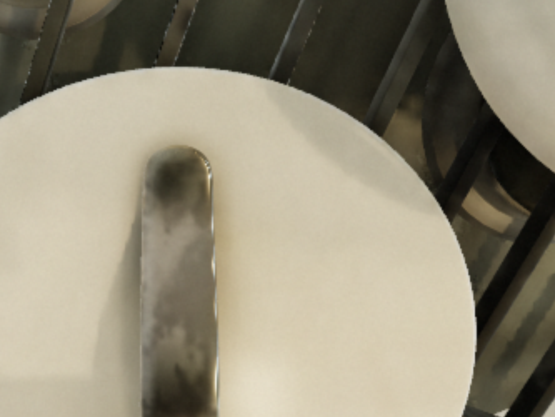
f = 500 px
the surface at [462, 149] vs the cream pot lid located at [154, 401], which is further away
The surface at [462, 149].
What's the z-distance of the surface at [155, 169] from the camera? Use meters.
Around 0.142 m.
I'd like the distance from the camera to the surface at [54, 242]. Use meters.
Around 0.143 m.
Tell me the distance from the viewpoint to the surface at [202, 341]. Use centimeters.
Around 13.7 cm.
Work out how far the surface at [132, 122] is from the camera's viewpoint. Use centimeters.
Around 14.1 cm.
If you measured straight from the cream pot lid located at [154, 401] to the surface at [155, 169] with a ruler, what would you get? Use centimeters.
Around 6.5 cm.
